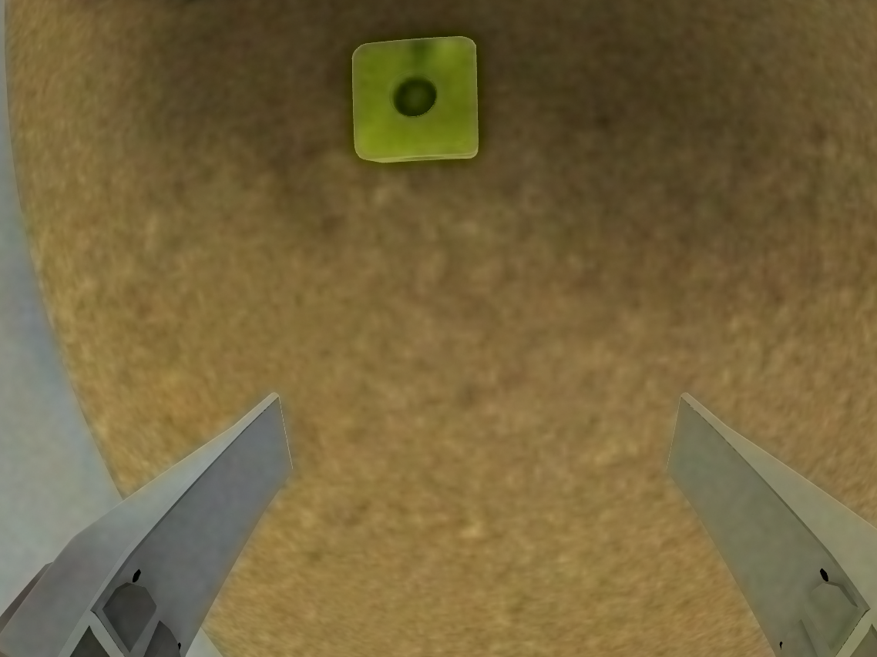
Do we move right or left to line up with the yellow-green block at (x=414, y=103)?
Left
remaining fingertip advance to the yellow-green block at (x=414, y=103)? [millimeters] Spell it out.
Fifty-three millimetres
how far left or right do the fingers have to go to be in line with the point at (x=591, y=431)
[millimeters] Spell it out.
Right: forty-four millimetres
